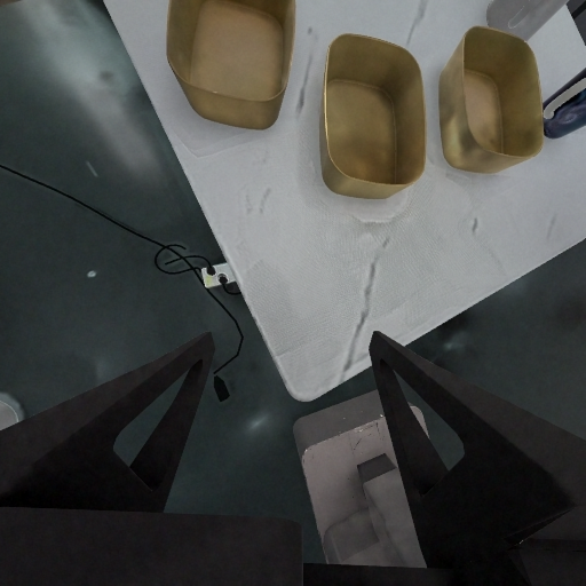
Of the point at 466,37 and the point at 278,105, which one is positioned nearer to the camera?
the point at 278,105

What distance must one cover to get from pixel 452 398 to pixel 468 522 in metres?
0.030

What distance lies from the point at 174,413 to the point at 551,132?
576mm

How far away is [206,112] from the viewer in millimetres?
216

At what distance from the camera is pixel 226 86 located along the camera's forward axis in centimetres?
23.3

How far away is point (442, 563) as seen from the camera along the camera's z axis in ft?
0.197

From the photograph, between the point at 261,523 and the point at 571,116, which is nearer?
the point at 261,523

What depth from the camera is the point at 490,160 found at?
254 millimetres

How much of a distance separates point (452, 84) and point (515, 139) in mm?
121

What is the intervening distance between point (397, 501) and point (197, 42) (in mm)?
1019

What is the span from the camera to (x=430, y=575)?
5.4cm

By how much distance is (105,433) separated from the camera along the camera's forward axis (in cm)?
5.2

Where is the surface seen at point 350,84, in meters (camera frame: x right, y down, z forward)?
(0.075, -0.271, 0.260)

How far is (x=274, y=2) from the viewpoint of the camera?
0.779 ft

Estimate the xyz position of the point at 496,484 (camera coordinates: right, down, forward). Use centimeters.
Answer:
(4.5, 4.3, 4.5)

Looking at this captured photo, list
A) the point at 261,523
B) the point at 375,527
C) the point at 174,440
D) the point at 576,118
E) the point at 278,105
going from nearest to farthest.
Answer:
the point at 261,523, the point at 174,440, the point at 278,105, the point at 576,118, the point at 375,527

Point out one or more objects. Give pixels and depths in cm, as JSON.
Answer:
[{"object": "white power strip", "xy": [221, 268], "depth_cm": 90.2}, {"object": "gold container", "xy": [506, 131], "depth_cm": 29.1}]

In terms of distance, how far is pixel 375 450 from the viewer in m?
0.745
